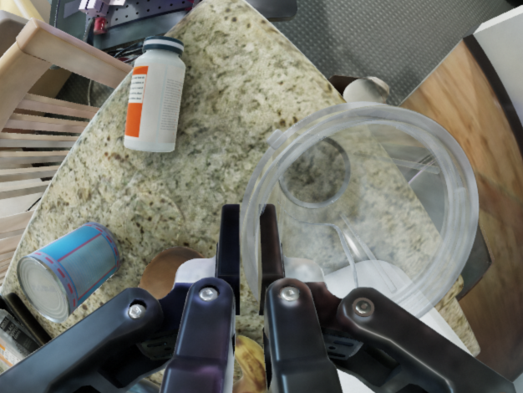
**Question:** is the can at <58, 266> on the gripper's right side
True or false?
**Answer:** false

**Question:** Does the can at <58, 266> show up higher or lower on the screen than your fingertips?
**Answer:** lower

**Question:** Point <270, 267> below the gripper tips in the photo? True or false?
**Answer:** true

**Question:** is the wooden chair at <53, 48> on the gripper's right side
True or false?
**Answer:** false

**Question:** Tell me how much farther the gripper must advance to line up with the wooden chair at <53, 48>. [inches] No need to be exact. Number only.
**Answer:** 7

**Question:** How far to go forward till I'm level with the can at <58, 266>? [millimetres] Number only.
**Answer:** 42

